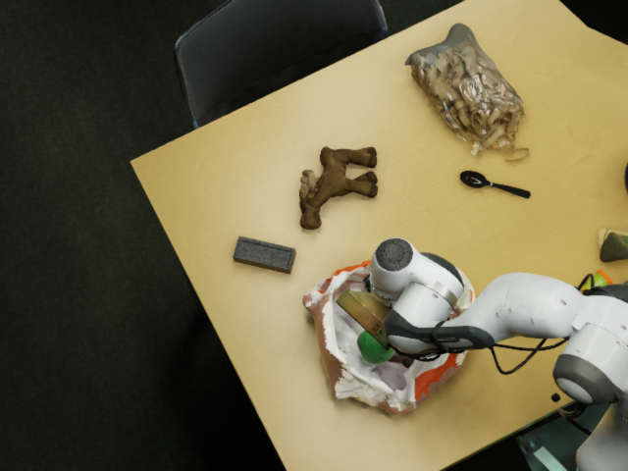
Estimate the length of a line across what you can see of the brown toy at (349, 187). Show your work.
Physical span ≈ 16.7 cm
Edges: (300, 187), (377, 187)
Apparent span = 377 − 300 = 77 px
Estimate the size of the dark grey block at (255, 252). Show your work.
Physical span ≈ 12.8 cm
Edges: (235, 248), (294, 261)
Apparent span = √((294 − 235)² + (261 − 248)²) = 60 px
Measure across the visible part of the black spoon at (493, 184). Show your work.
Physical span ≈ 15.6 cm
Edges: (460, 176), (530, 193)
Apparent span = √((530 − 460)² + (193 − 176)²) = 72 px
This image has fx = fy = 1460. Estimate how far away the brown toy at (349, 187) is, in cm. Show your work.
Distance from the camera = focal length × physical span / apparent span = 1460 × 16.7 / 77 = 316.6 cm
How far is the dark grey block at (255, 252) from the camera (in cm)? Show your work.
Distance from the camera = focal length × physical span / apparent span = 1460 × 12.8 / 60 = 311.5 cm
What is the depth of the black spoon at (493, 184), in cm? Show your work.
Distance from the camera = focal length × physical span / apparent span = 1460 × 15.6 / 72 = 316.3 cm
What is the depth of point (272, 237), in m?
3.122
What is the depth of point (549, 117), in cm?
319.1
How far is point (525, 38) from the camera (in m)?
3.257
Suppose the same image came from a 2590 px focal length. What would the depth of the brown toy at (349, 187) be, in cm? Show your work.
Distance from the camera = focal length × physical span / apparent span = 2590 × 16.7 / 77 = 561.7 cm
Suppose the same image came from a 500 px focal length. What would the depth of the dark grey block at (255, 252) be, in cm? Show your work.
Distance from the camera = focal length × physical span / apparent span = 500 × 12.8 / 60 = 106.7 cm
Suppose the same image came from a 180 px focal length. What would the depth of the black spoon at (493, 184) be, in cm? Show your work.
Distance from the camera = focal length × physical span / apparent span = 180 × 15.6 / 72 = 39.0 cm
